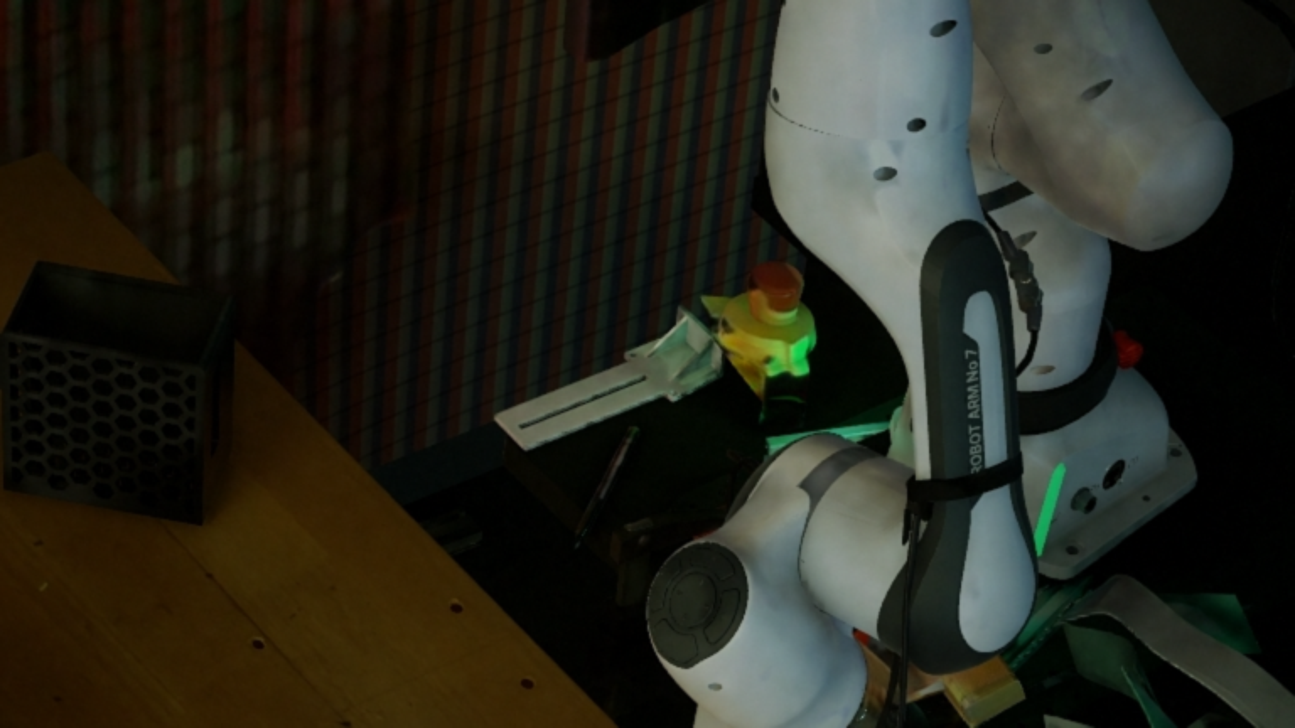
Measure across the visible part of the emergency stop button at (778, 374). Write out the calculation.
True size ≈ 11.3 cm
Edges: (748, 278), (795, 428)
Size in the image = √((795 - 748)² + (428 - 278)²) = 157 px
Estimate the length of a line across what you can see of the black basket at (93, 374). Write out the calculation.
True size ≈ 15.6 cm
Edges: (95, 506), (136, 278)
Size in the image = √((136 - 95)² + (506 - 278)²) = 232 px
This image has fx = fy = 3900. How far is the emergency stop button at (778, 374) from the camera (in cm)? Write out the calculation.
Distance from the camera = focal length · true size / size in the image = 3900 · 11.3 / 157 = 280.7 cm
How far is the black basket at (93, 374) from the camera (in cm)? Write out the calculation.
Distance from the camera = focal length · true size / size in the image = 3900 · 15.6 / 232 = 262.2 cm
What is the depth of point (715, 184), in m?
3.746
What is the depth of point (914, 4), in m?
2.058
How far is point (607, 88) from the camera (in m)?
3.571
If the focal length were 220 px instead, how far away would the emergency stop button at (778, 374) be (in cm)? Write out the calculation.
Distance from the camera = focal length · true size / size in the image = 220 · 11.3 / 157 = 15.8 cm
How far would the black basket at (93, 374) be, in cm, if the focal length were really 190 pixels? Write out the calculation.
Distance from the camera = focal length · true size / size in the image = 190 · 15.6 / 232 = 12.8 cm
